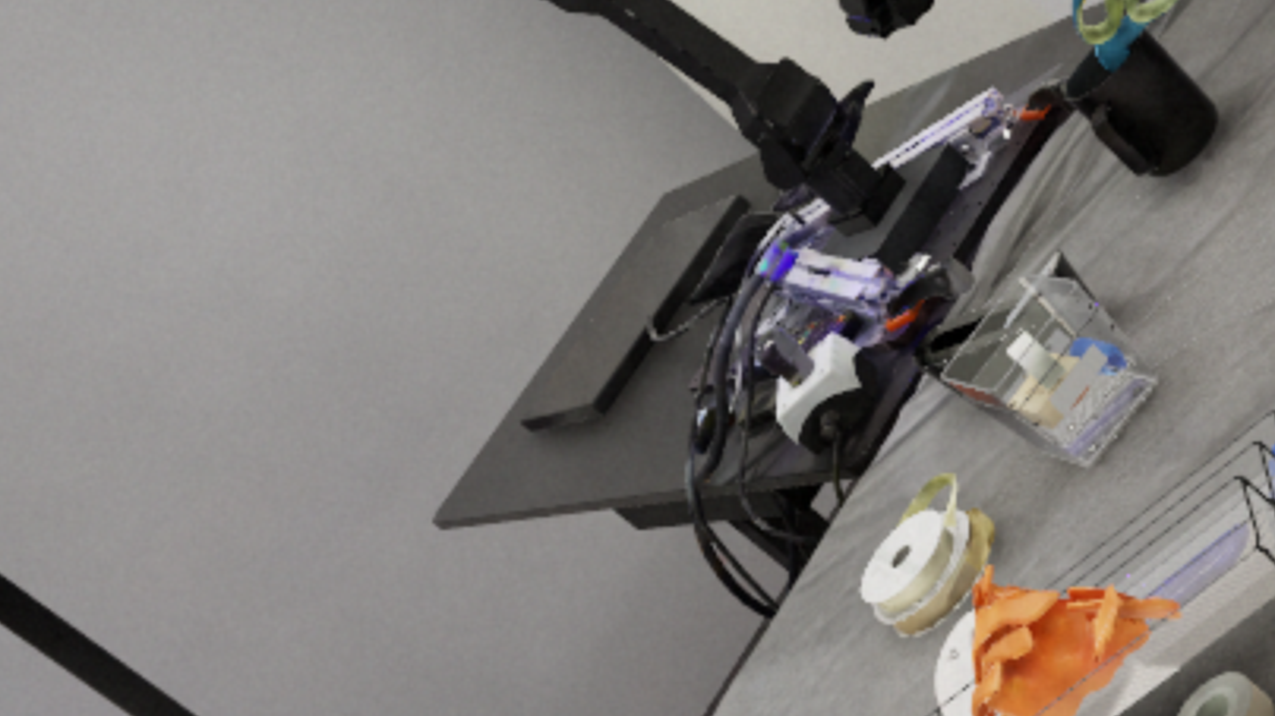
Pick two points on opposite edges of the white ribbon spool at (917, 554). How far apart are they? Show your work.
Real size ≈ 10.3 cm
Opposite edges: (877, 611), (956, 500)
Apparent size = √((956 − 877)² + (611 − 500)²) = 136 px
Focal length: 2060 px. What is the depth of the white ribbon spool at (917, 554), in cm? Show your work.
Depth = focal length × real size / apparent size = 2060 × 10.3 / 136 = 156.0 cm
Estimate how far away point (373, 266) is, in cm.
335.4
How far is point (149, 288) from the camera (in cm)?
317.7
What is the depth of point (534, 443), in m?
2.641
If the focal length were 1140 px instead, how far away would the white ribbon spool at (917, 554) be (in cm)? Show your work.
Depth = focal length × real size / apparent size = 1140 × 10.3 / 136 = 86.3 cm
